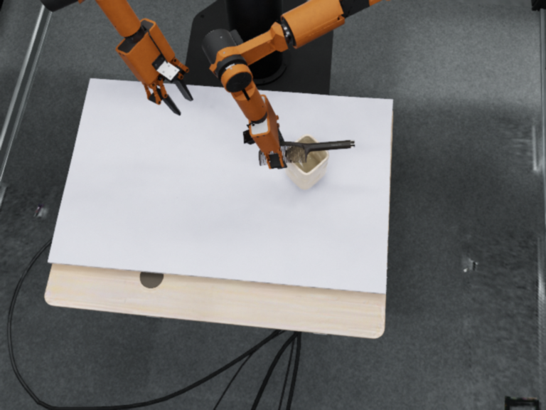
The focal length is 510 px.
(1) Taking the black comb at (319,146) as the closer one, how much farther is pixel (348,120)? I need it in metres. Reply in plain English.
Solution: Subtracting the depth of the black comb at (319,146) from that of pixel (348,120) gives 0.17m.
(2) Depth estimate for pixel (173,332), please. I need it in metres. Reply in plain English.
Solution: Pixel (173,332) has a depth from the camera of 1.77m.
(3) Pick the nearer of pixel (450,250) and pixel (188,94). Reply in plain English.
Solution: Pixel (450,250) and pixel (188,94) differ in depth, and the closer of them is pixel (188,94).
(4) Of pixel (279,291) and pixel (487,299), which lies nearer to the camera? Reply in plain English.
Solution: Pixel (279,291) and pixel (487,299) differ in depth, and the closer of them is pixel (279,291).
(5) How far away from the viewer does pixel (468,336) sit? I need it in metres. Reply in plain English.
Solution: The camera's distance to pixel (468,336) comes out to 1.74m.
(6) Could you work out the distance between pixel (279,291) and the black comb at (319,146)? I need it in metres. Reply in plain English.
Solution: distance from pixel (279,291) to the black comb at (319,146) is roughly 0.35m
